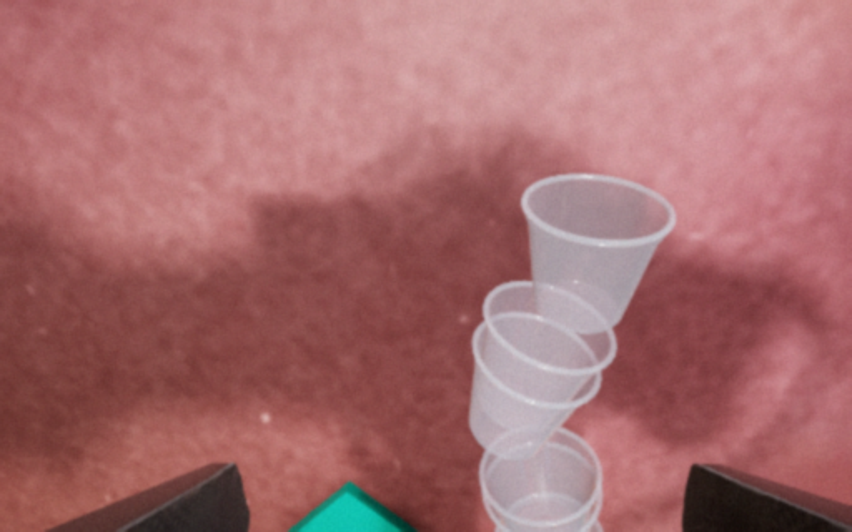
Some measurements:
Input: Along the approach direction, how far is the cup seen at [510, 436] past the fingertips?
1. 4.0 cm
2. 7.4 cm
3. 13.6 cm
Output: 2. 7.4 cm
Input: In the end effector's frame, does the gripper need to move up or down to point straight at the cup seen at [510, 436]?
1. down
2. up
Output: 1. down
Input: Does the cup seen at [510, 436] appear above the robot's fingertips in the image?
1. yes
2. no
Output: 1. yes
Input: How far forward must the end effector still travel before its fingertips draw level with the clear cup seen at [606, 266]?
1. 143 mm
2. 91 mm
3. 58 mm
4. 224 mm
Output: 3. 58 mm
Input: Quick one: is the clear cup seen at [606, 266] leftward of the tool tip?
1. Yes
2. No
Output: 2. No
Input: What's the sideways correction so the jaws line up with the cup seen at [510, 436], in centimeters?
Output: 2.0 cm right
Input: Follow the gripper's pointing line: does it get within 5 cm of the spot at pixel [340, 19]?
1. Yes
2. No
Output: 2. No
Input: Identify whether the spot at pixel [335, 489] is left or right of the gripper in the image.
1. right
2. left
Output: 2. left
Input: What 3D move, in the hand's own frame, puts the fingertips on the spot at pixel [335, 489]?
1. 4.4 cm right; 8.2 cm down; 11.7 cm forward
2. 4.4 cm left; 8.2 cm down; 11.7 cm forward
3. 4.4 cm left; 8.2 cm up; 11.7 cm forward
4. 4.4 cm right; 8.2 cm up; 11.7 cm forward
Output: 2. 4.4 cm left; 8.2 cm down; 11.7 cm forward
